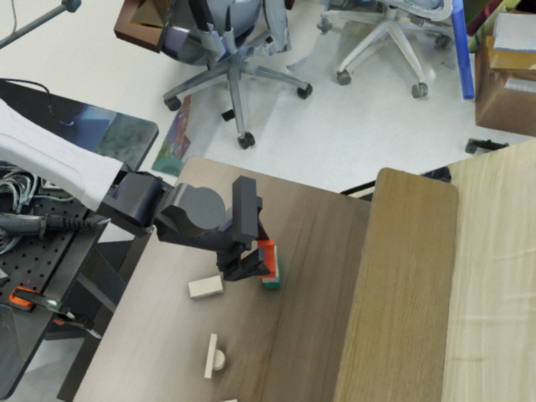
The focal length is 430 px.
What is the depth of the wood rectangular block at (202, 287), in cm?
78.2
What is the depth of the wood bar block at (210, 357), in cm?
66.9
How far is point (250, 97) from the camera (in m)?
1.98
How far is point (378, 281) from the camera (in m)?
0.70
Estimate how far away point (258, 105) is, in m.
1.95
